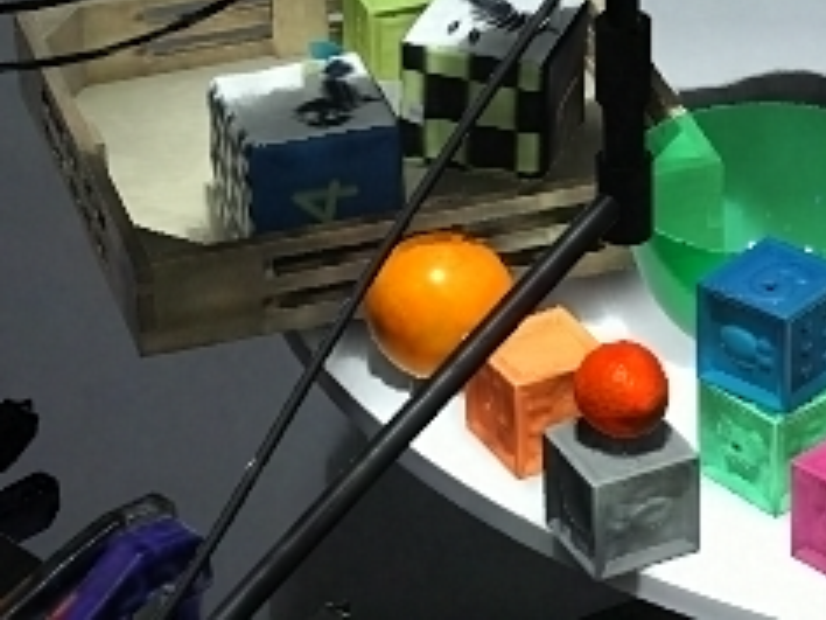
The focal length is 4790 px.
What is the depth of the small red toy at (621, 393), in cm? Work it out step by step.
True span ≈ 4.4 cm
Edges: (621, 339), (621, 436)
Apparent span = 436 - 339 = 97 px
Distance from the camera = focal length × true span / apparent span = 4790 × 4.4 / 97 = 217.3 cm
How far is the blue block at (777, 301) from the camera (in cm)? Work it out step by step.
True span ≈ 8.3 cm
Edges: (777, 241), (777, 413)
Apparent span = 413 - 241 = 172 px
Distance from the camera = focal length × true span / apparent span = 4790 × 8.3 / 172 = 231.1 cm
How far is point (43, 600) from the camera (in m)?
2.007
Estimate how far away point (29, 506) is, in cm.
227.0
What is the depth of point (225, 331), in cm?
233.9
